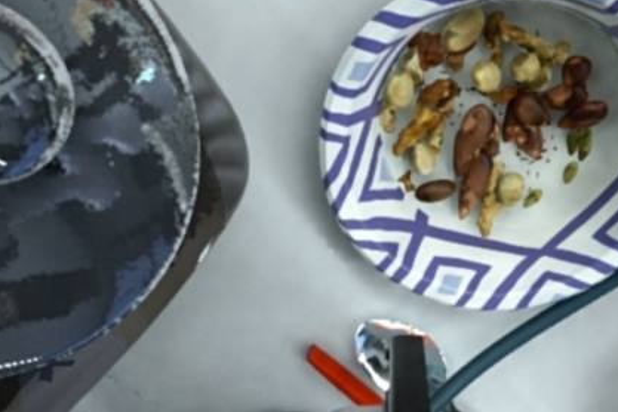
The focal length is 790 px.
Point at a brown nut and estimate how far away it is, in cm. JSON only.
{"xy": [472, 141], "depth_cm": 33.7}
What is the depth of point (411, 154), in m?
0.344
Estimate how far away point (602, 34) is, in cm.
32.7
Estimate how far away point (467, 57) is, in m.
0.332
